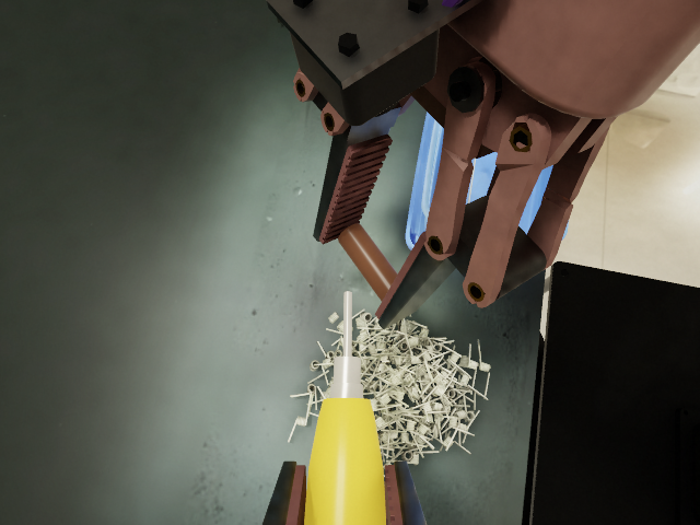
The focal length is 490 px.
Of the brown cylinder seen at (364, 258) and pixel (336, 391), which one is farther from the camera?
the brown cylinder seen at (364, 258)
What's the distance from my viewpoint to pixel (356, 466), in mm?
around 147 mm
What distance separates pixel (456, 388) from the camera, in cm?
around 25 cm
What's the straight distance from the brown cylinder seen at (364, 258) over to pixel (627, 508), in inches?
around 28 in
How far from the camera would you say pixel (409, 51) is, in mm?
around 96 mm
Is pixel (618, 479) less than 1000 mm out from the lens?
yes
